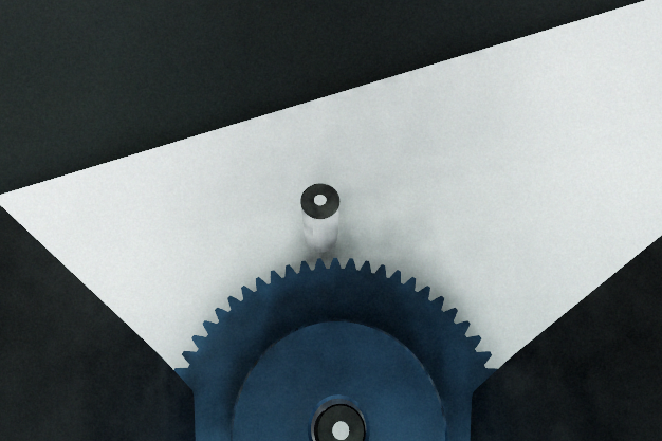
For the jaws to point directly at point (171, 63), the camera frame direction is up.
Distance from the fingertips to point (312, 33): 4.4 in.
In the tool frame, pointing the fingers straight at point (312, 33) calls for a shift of 0.2 in left and 3.0 in up.
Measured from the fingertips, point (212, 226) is 2.1 in away.
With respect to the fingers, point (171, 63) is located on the left.
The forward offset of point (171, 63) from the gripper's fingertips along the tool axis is 3.0 in.
